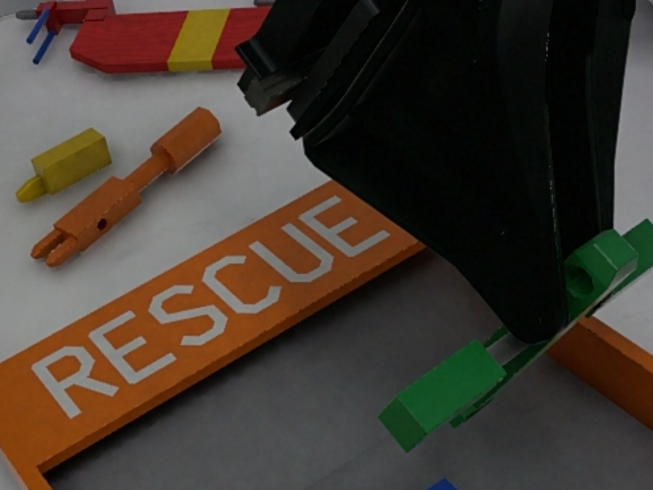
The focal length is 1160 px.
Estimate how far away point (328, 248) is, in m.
0.425
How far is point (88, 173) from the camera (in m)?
0.566
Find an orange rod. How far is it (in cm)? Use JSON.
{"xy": [108, 206], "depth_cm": 52.6}
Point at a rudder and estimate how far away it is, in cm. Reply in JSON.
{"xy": [146, 33], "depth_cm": 64.3}
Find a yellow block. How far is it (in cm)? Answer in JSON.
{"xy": [77, 154], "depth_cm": 55.6}
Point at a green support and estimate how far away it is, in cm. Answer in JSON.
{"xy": [591, 269], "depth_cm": 27.8}
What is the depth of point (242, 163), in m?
0.550
